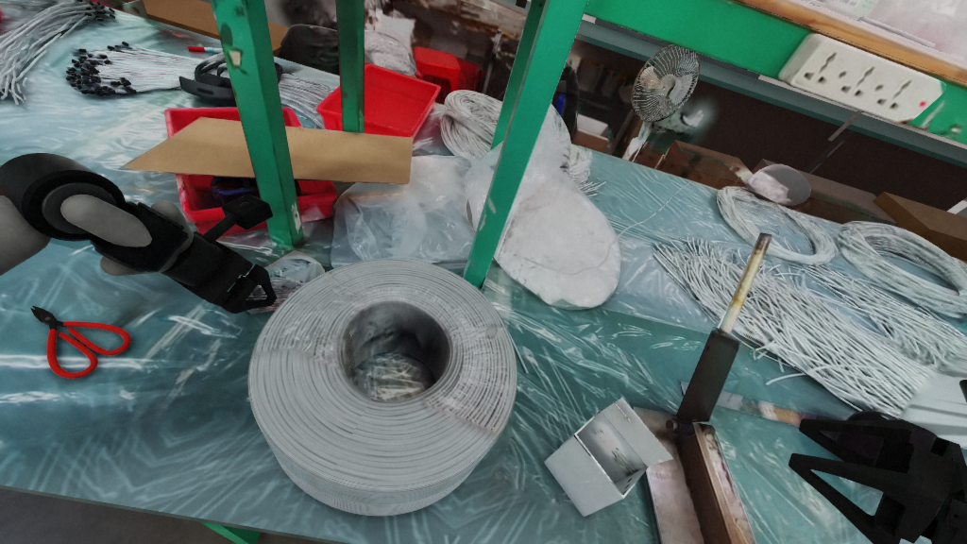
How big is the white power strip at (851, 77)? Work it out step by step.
Physical span ≈ 17.1 cm
Edges: (795, 56), (927, 106)
Apparent span = √((927 - 795)² + (106 - 56)²) = 141 px
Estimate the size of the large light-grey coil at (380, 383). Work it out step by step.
Physical span ≈ 30.1 cm
Edges: (266, 440), (503, 322)
Apparent span = √((503 - 266)² + (440 - 322)²) = 265 px
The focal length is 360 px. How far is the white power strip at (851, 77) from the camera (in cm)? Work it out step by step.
Distance = focal length × physical span / apparent span = 360 × 17.1 / 141 = 43.7 cm
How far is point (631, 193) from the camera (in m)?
1.163
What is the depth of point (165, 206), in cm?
36.5
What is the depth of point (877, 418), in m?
0.716
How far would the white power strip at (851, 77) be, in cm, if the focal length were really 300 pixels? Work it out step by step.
Distance = focal length × physical span / apparent span = 300 × 17.1 / 141 = 36.4 cm
